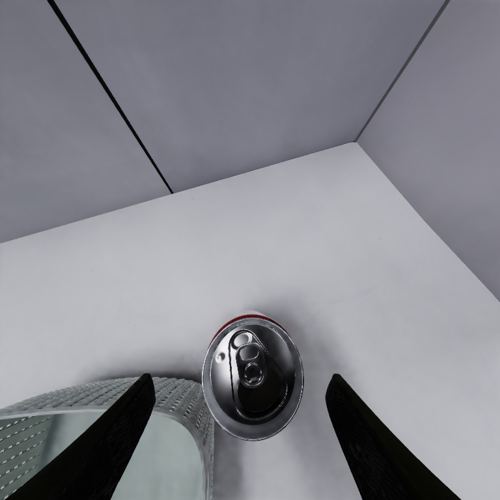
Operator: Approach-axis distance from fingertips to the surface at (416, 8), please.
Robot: Approx. 16.8 centimeters.
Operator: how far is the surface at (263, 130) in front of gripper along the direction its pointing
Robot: Estimated 21.4 centimeters.
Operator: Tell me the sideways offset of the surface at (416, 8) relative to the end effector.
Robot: 20.1 centimeters to the right or so.
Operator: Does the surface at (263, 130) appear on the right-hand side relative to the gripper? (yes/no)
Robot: Yes.
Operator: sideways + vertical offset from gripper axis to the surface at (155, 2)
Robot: In the tool frame, pointing the fingers straight at the surface at (155, 2) calls for a shift of 6.9 centimeters to the left and 26.2 centimeters up.
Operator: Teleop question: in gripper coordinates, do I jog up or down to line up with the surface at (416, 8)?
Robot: In the gripper's frame, the vertical direction toward the surface at (416, 8) is up.
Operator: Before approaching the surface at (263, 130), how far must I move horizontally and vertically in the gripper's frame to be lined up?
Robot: Shift 2.7 centimeters to the right and 22.9 centimeters up.
